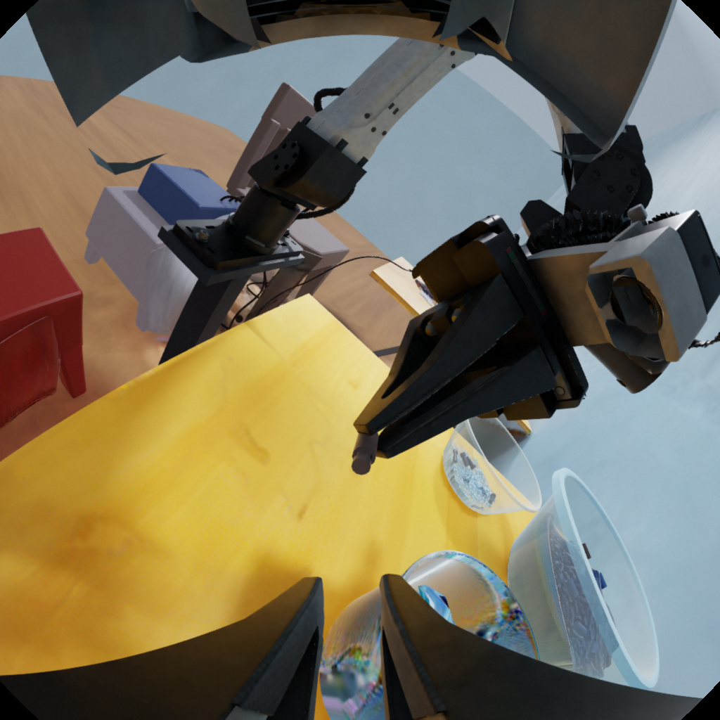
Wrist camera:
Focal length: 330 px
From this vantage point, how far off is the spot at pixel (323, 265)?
1.086 m

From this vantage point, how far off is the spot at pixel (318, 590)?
0.063 m

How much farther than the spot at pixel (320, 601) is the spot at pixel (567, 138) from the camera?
0.091 m

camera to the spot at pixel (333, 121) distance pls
0.254 m

